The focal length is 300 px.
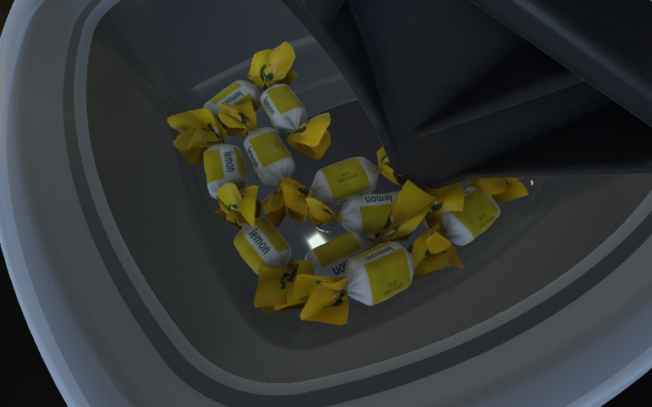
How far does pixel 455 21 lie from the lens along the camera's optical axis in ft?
0.182

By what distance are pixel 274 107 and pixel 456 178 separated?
0.254ft

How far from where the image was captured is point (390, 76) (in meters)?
0.072

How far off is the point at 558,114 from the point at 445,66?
2.6 cm

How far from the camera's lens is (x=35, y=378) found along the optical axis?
9.8 cm

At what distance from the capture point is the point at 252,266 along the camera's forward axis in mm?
100

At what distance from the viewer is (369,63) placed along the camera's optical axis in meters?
0.070

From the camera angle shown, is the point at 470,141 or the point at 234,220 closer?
the point at 470,141

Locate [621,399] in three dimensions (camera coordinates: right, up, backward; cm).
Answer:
(9.1, -6.1, -9.4)

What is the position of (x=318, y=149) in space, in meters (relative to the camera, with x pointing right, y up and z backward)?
(-0.003, 0.023, -0.128)

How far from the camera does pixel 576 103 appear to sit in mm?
61

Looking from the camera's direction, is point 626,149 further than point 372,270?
No

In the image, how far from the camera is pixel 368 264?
3.48 inches

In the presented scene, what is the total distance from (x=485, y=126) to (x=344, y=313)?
59 millimetres

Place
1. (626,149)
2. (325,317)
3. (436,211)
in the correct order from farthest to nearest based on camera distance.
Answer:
(436,211) > (325,317) > (626,149)

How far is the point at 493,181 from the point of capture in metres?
0.109

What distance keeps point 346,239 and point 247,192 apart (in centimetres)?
3.8
